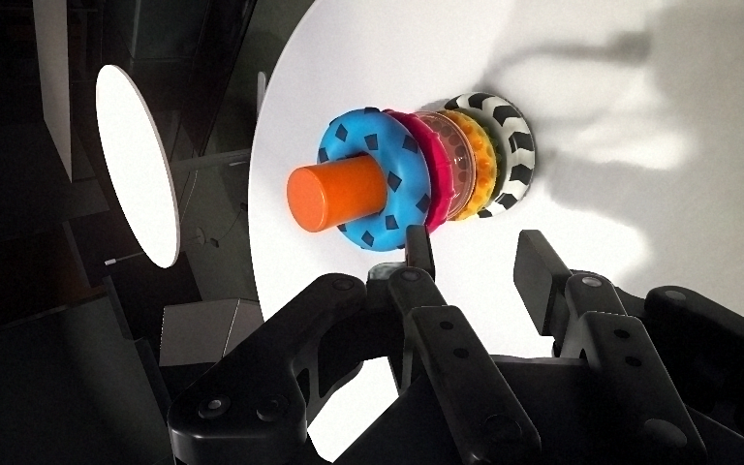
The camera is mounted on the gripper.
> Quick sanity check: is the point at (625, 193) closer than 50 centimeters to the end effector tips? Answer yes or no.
yes
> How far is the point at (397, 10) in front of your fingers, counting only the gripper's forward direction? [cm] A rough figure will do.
32 centimeters
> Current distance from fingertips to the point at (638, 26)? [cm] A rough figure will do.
22 centimeters
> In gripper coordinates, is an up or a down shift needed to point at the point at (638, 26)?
up
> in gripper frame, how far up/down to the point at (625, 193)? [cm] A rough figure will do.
down by 3 centimeters
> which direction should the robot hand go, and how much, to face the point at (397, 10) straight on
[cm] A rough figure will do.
left by 2 centimeters, then up by 9 centimeters
